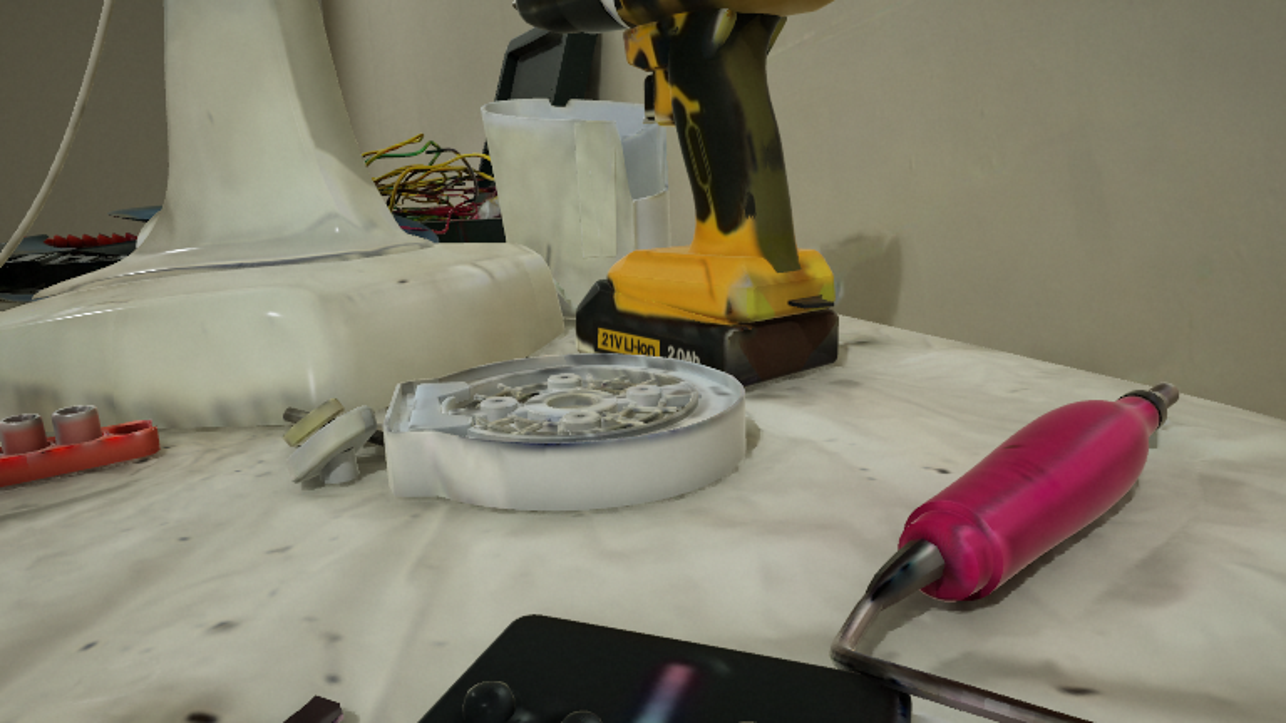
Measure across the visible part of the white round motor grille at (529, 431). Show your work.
Actual size ~ 11.0 cm
Endpoints: (383, 431), (745, 431)
Apparent size = 745 - 383 = 362 px
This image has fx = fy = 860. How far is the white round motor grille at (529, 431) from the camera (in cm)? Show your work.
Depth = focal length * actual size / apparent size = 860 * 11.0 / 362 = 26.1 cm
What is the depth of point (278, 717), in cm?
15.9
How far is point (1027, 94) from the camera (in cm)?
44.3
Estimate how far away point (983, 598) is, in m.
0.193
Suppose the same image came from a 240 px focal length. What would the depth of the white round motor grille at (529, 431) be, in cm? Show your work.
Depth = focal length * actual size / apparent size = 240 * 11.0 / 362 = 7.3 cm
